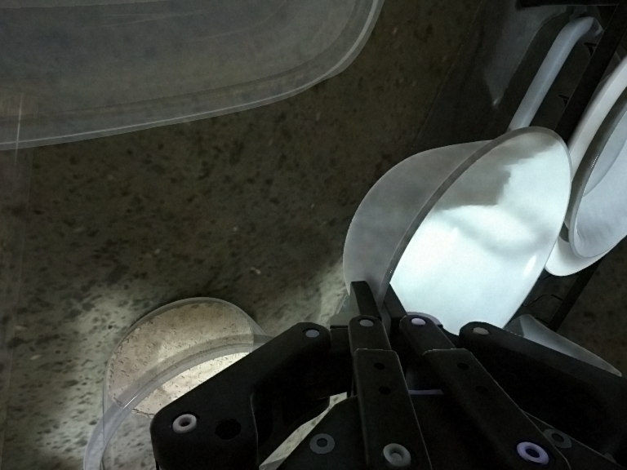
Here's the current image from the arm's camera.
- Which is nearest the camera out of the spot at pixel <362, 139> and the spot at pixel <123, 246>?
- The spot at pixel <123, 246>.
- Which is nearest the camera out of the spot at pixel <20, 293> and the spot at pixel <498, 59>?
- The spot at pixel <20, 293>.
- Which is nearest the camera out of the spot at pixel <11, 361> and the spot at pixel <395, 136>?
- The spot at pixel <11, 361>.
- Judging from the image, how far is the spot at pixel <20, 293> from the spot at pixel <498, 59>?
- The distance is about 0.381 m.
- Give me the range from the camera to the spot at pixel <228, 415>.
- Maybe 0.081 m.
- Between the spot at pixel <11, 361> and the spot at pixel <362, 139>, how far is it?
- The distance is about 0.273 m.
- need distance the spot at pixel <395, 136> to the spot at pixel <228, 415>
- 0.263 m or so.
